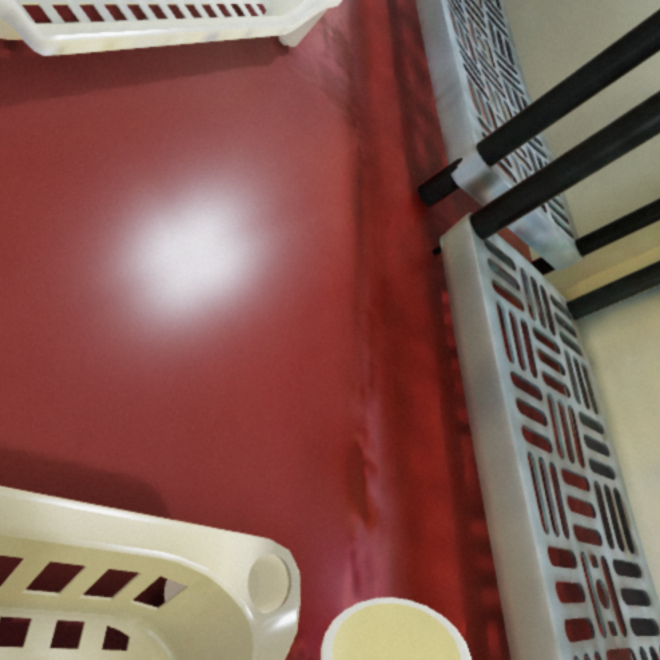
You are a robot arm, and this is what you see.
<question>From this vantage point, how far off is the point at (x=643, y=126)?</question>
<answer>The camera is 33.6cm from the point at (x=643, y=126).</answer>
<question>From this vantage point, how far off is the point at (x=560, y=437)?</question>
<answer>The camera is 39.1cm from the point at (x=560, y=437).</answer>
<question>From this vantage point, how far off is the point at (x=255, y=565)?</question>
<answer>The camera is 16.7cm from the point at (x=255, y=565).</answer>
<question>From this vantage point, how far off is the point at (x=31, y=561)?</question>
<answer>The camera is 12.3cm from the point at (x=31, y=561).</answer>
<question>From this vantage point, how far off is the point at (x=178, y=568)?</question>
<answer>The camera is 13.9cm from the point at (x=178, y=568).</answer>
